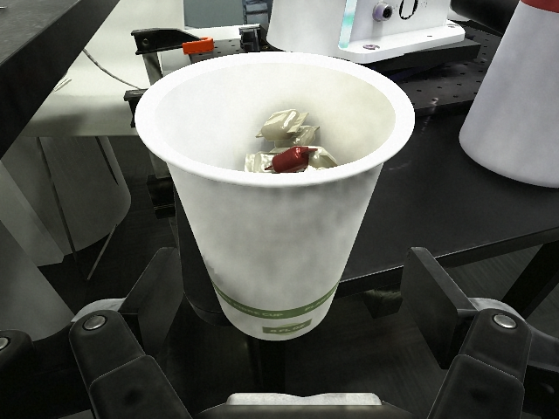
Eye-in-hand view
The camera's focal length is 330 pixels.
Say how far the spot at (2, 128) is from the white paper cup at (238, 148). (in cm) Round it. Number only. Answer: 15
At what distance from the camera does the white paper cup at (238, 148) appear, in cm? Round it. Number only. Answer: 16
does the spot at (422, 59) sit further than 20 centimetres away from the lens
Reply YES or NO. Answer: YES
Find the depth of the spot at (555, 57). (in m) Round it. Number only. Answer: 0.20
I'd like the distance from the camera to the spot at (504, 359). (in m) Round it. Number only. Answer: 0.07
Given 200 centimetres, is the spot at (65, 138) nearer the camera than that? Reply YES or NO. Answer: YES
